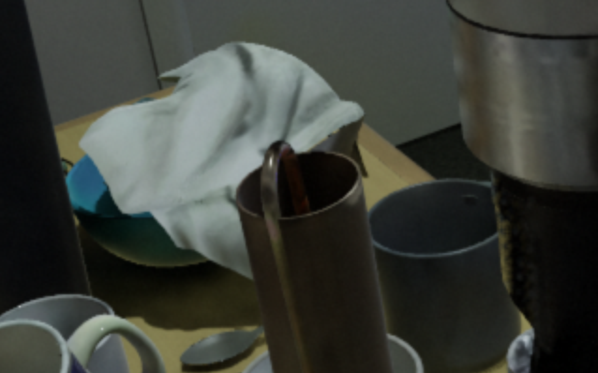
am i right that the spot at pixel x=332, y=255 is further from camera than the spot at pixel x=312, y=79 No.
Between the spot at pixel x=201, y=193 and the spot at pixel x=355, y=368, what's closest to the camera? The closer one is the spot at pixel x=355, y=368.
what is distance of the spot at pixel x=51, y=154 to the camera I'd estimate 39.6 inches.
What's the z-distance of the spot at pixel x=224, y=124 from the camera? Looks like 43.1 inches.
For this image, determine the depth of the spot at pixel x=227, y=334. That's 42.1 inches.
Compute the norm of the vector from the spot at pixel x=51, y=154 to the spot at pixel x=227, y=334. Just about 6.3 inches.
